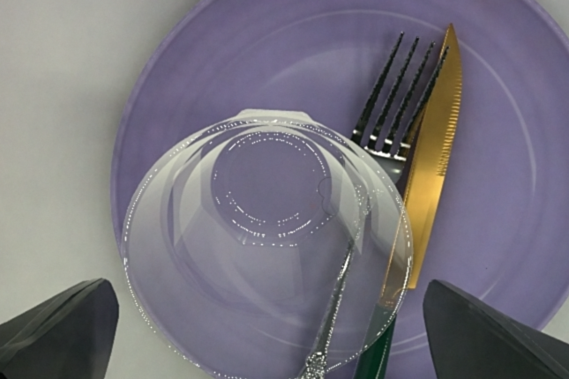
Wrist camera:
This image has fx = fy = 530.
Query: Estimate how much forward motion is left before the fingertips draw even with the clear glass at pixel (231, 286).
Result: 0.027 m
Query: Distance, please: fingertips to the silver fork at pixel (384, 159).
Result: 0.105 m
Query: Lateral shift needed to align the end effector with the clear glass at pixel (231, 286)?
Result: left 0.014 m
